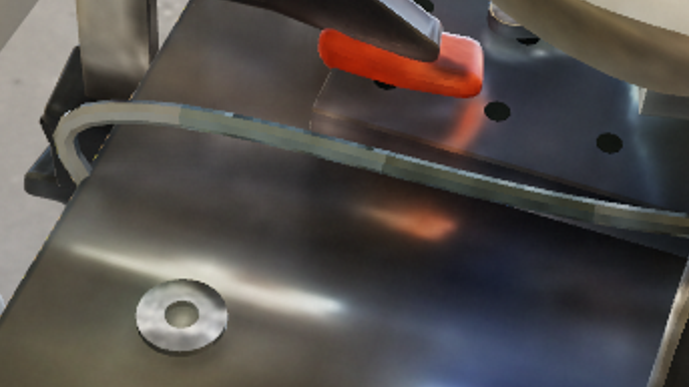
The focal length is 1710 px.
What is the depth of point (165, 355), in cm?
33.8
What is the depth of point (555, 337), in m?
0.351
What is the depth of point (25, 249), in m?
1.337
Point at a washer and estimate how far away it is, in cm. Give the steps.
Position in the image: (183, 337)
Opposite edges: (136, 317), (226, 317)
Size in the image = 226 − 136 = 90 px
Actual size ≈ 1.8 cm
Depth = focal length × actual size ÷ size in the image = 1710 × 1.8 ÷ 90 = 34.2 cm
